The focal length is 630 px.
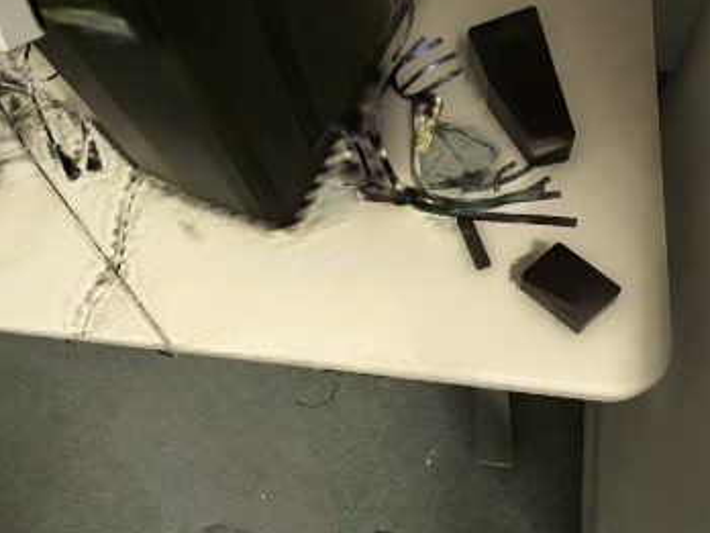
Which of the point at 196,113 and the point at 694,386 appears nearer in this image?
the point at 196,113

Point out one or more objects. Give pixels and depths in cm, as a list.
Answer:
- small black box [496, 52]: 62.7 cm

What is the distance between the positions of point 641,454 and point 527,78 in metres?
0.480

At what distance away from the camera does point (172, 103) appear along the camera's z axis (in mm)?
471

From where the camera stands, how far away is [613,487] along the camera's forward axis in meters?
0.950

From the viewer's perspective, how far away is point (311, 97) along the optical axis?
21.86 inches

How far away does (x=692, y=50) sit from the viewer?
0.755 meters

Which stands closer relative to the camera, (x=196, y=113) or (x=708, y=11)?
(x=196, y=113)

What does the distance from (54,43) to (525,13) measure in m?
0.439

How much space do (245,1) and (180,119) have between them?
111 mm

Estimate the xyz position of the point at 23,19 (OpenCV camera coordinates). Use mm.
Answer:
(-205, -151, 356)

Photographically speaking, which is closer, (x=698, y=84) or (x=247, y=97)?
(x=247, y=97)

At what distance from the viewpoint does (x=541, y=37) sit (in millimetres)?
626

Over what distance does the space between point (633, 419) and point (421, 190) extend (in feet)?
1.511

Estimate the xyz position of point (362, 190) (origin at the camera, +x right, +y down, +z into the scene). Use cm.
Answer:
(0.0, -7.4, 62.3)

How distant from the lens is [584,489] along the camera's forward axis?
116.7cm

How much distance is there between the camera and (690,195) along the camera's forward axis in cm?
71.5

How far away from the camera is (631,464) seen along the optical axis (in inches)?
33.81
